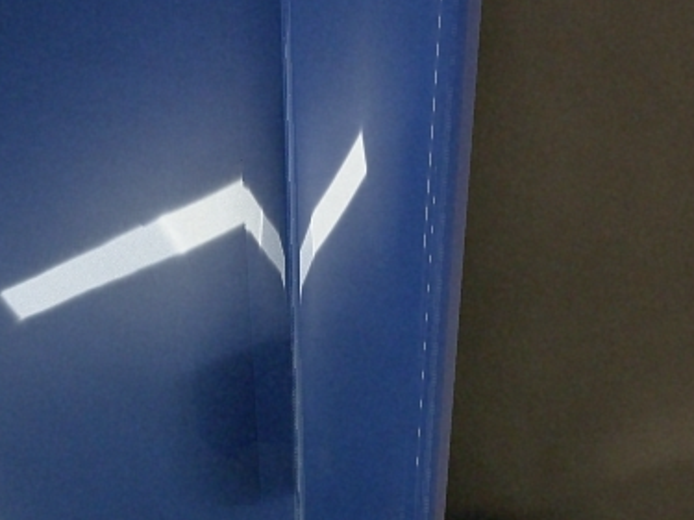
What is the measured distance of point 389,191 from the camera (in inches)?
3.19

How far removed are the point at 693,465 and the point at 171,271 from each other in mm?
64

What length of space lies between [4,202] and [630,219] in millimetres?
73

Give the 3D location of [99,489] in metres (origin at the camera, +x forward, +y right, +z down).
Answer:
(0.156, -0.035, 0.033)

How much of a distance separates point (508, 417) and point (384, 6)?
68 millimetres

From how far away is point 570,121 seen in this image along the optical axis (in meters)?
0.109

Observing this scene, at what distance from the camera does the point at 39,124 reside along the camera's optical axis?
126 millimetres

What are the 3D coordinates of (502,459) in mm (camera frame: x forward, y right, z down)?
(134, 19, 24)

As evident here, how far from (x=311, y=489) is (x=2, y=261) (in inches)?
2.36

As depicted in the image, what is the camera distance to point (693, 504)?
0.128 m

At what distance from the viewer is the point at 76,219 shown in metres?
0.132

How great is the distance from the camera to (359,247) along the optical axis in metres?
0.084

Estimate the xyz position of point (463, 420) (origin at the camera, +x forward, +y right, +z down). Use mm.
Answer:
(132, 14, 19)

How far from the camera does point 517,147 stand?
11.2cm

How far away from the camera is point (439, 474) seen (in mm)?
98

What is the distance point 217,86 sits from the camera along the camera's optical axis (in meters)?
0.116
